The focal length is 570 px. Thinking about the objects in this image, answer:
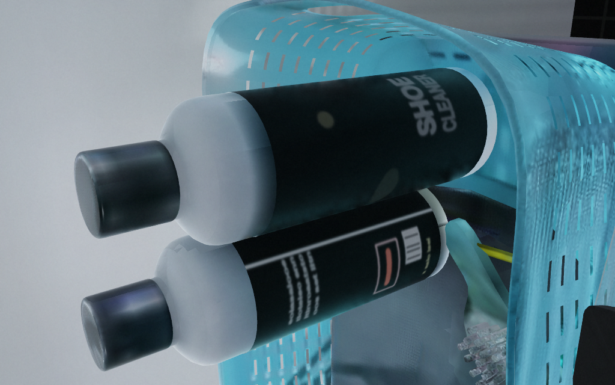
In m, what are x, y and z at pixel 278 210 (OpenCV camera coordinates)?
(-0.010, 0.006, 0.188)

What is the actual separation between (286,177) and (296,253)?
0.047m

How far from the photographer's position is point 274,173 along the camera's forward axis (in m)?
0.180

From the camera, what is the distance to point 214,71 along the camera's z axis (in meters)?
0.279

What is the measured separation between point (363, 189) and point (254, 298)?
56 millimetres

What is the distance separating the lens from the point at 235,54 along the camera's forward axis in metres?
0.277

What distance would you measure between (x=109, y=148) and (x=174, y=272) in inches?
2.18

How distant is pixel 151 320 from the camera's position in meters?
0.197

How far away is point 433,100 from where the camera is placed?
22.4 centimetres

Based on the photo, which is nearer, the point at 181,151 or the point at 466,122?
the point at 181,151

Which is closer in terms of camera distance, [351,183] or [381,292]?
[351,183]

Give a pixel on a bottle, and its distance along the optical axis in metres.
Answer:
(306,174), 0.188 metres

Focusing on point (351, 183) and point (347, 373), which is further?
point (347, 373)

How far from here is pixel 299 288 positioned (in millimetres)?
218

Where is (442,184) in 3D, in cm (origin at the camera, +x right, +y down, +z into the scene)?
(6.7, -0.4, 28.1)

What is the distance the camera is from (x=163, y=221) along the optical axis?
0.589 ft

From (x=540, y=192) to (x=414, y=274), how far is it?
0.370 ft

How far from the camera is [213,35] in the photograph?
10.43 inches
